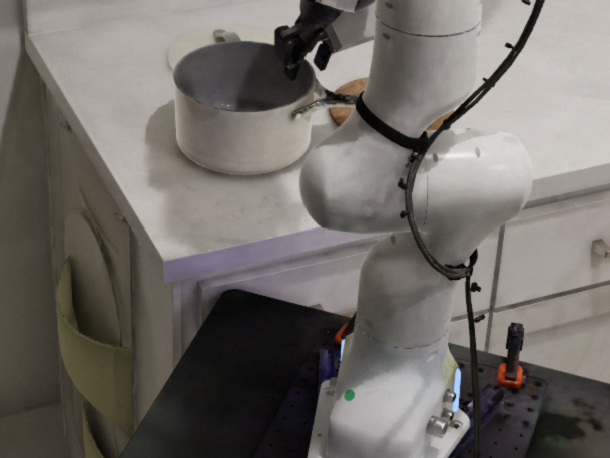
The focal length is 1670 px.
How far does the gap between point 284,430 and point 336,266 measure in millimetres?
361

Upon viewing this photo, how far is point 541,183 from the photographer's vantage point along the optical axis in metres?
2.38

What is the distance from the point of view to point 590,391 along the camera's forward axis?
83.93 inches

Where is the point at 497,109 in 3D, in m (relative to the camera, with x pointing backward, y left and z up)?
(-2.516, -0.289, 0.179)

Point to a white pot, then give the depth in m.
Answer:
[211,85], 2.452 m

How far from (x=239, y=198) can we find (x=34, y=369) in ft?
2.98

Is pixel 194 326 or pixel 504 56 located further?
pixel 504 56

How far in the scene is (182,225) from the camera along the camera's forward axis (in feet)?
7.34

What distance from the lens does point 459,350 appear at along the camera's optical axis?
86.06 inches

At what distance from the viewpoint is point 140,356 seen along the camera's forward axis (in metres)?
2.49

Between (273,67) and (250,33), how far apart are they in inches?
9.52

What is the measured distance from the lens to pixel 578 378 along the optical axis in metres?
2.15

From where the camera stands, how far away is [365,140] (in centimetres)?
176.4

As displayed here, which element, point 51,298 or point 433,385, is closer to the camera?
point 433,385

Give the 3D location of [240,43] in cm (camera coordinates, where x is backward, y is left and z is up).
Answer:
(-243.0, 9.3, 26.9)

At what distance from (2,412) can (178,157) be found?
90.8cm

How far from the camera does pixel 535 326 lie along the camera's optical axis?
256.0 cm

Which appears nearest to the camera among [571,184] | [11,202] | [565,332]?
[571,184]
